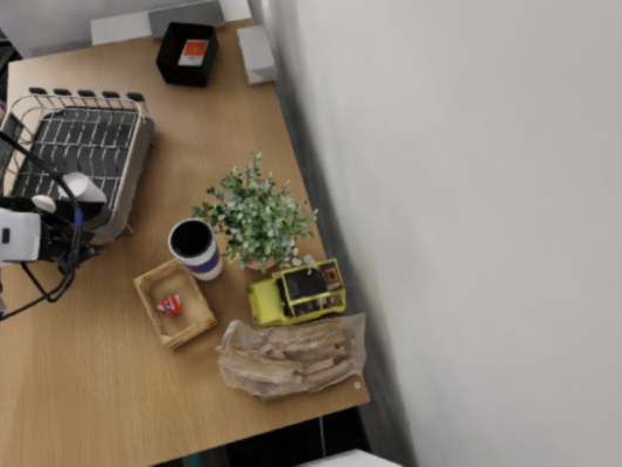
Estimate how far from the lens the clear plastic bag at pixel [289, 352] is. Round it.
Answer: 0.79 metres
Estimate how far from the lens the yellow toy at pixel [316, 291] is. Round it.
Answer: 0.80 metres
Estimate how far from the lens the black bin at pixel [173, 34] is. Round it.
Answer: 1.19 metres
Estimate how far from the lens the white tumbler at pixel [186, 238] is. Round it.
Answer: 0.85 metres
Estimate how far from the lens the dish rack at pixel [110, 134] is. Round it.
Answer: 1.05 metres
